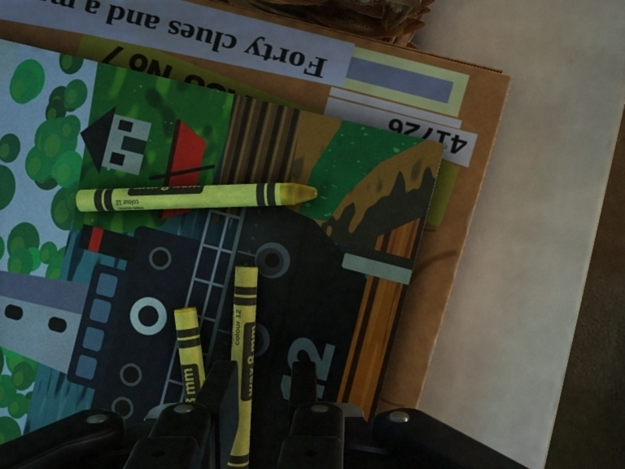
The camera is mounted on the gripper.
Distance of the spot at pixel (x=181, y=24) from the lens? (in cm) Around 23.7cm
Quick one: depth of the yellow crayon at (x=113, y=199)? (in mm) Around 221mm
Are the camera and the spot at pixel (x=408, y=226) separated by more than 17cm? Yes
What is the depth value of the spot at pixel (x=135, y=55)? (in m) Around 0.238m
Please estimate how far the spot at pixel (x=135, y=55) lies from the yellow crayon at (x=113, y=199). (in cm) Around 6.0cm
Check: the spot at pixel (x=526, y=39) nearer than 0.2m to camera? No
